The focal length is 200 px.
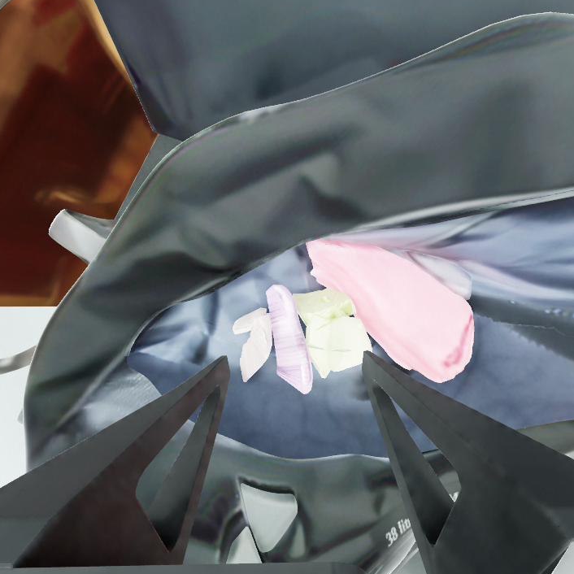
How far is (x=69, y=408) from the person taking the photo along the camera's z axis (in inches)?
7.93

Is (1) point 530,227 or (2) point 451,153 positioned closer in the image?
(2) point 451,153

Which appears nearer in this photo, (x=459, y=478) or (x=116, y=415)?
(x=459, y=478)

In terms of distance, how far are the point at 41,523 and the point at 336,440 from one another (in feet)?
0.931

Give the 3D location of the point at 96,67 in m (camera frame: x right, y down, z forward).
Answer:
(-0.324, -0.376, 0.330)

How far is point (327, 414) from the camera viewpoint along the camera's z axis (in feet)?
0.839

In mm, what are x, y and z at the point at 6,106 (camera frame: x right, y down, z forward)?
(-380, -248, 269)

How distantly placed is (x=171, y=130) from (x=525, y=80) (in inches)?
15.72

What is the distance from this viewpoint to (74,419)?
0.648 feet

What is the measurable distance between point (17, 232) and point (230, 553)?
519 millimetres

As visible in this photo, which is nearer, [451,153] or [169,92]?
[451,153]

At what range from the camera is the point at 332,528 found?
164 millimetres

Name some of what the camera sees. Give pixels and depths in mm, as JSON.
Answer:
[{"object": "purple towel", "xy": [295, 344], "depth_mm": 220}, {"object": "folded pink towel", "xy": [421, 342], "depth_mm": 200}, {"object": "cloth", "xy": [455, 280], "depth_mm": 211}, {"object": "pale green towel", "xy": [330, 350], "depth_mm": 220}]

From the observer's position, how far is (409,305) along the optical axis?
21.0cm

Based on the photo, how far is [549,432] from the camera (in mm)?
148

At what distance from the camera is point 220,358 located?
10.4 cm

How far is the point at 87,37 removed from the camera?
306 millimetres

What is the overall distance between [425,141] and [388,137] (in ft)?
0.075
